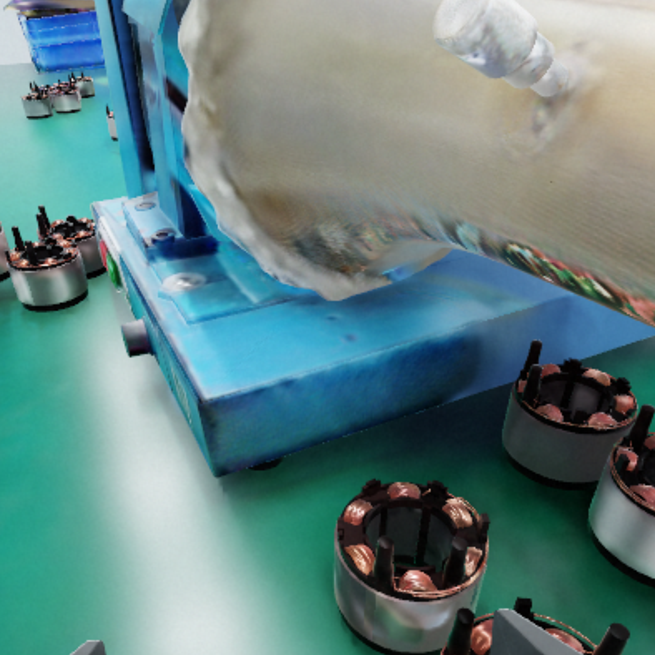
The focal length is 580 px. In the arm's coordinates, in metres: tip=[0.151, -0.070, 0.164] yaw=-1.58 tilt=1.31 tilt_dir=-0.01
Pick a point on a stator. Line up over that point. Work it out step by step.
Stator: at (434, 524)
Where the gripper would land: below the picture
Offset right in the picture ~ 0.049 m
Offset up in the picture ~ 0.075 m
Picture right, in the arm's axes = (cos(yaw), sin(yaw)) = (cos(-1.58), sin(-1.58)) = (-0.009, -1.000)
Picture up, in the arm's axes = (-sin(yaw), cos(yaw)) = (1.000, -0.009)
Move = offset right * picture right + offset up * picture up = 0.049 * (-0.009, -1.000) + 0.075 * (1.000, -0.009) = (0.075, -0.050) m
New position = tip + move = (0.151, -0.070) + (0.075, -0.050) = (0.226, -0.120) m
Length of the move = sqrt(0.075**2 + (-0.050)**2) = 0.090 m
Lined up already (within 0.02 m)? 0.090 >= 0.02, so no
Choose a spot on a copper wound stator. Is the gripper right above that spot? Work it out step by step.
Copper wound stator: at (60, 273)
Where the gripper would land: below the picture
Offset right in the picture ~ -0.147 m
Offset up in the picture ~ 0.314 m
Picture right, in the arm's axes = (cos(yaw), sin(yaw)) = (cos(-1.58), sin(-1.58)) = (-0.009, -1.000)
Picture up, in the arm's axes = (-sin(yaw), cos(yaw)) = (1.000, -0.009)
Move = offset right * picture right + offset up * picture up = -0.147 * (-0.009, -1.000) + 0.314 * (1.000, -0.009) = (0.315, 0.144) m
New position = tip + move = (0.151, -0.070) + (0.315, 0.144) = (0.466, 0.074) m
Length of the move = sqrt(0.315**2 + 0.144**2) = 0.346 m
Lined up (within 0.02 m)? 0.346 >= 0.02, so no
